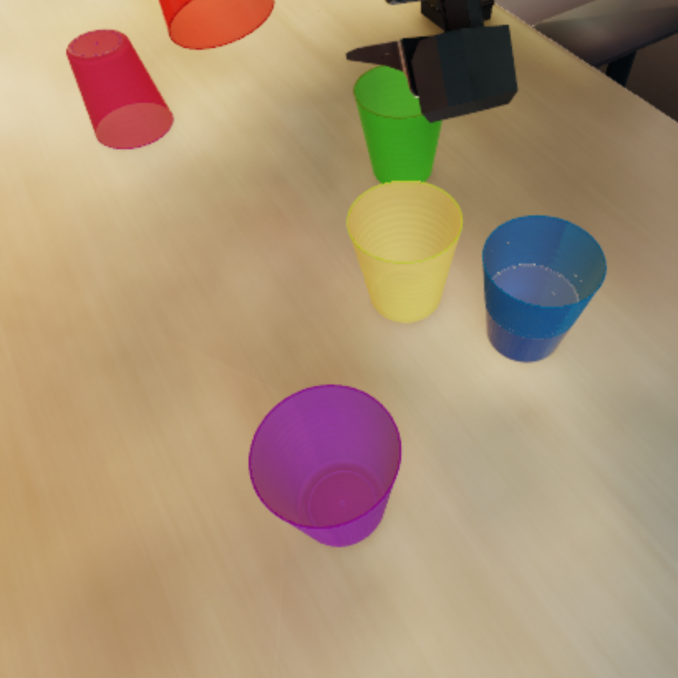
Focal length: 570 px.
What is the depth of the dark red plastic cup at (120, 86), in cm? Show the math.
Actual size ≈ 6.5 cm
Edge pixels: (84, 105), (149, 73)
Size in the image = √((149 - 84)² + (105 - 73)²) = 72 px
Depth = focal length × actual size / size in the image = 570 × 6.5 / 72 = 51.5 cm
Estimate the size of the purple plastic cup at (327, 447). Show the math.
Actual size ≈ 7.9 cm
Edge pixels: (299, 530), (349, 386)
Size in the image = √((349 - 299)² + (530 - 386)²) = 152 px
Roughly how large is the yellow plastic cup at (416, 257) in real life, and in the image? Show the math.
Actual size ≈ 9.7 cm
Edge pixels: (391, 181), (434, 310)
Size in the image = √((434 - 391)² + (310 - 181)²) = 136 px
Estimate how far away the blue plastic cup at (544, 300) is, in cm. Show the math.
Actual size ≈ 9.7 cm
Edge pixels: (544, 215), (544, 358)
Size in the image = 358 - 215 = 143 px
Depth = focal length × actual size / size in the image = 570 × 9.7 / 143 = 38.7 cm
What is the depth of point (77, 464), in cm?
36.9
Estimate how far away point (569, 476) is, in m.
0.360
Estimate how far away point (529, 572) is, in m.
0.329
